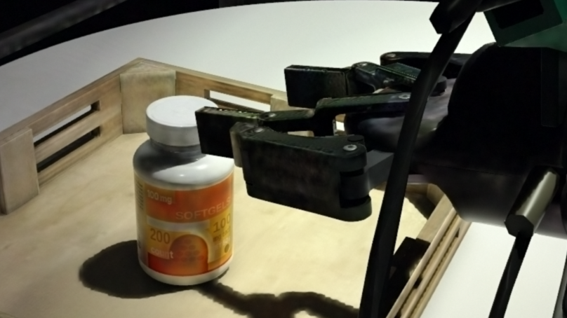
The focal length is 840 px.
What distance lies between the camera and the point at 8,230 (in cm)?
52.3

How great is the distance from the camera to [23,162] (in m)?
0.540

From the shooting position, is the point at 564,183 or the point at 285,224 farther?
the point at 285,224

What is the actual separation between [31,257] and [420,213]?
249mm

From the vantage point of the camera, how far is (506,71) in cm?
30.8

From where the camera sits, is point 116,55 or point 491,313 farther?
point 116,55

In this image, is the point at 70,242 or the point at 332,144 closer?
the point at 332,144

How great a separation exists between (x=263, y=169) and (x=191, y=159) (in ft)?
0.414

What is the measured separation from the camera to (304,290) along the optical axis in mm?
481

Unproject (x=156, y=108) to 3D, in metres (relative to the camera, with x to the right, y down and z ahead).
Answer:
(-0.069, -0.028, 0.456)

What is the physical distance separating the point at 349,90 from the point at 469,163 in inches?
4.68

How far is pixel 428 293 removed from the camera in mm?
469

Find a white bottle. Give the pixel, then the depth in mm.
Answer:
(189, 251), 466 mm

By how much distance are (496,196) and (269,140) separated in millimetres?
89

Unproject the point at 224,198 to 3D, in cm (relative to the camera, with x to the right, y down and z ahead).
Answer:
(-3.3, 2.2, 46.4)

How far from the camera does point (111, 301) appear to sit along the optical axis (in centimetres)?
46.6

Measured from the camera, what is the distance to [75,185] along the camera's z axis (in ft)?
1.882

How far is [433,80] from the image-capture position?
0.204 meters
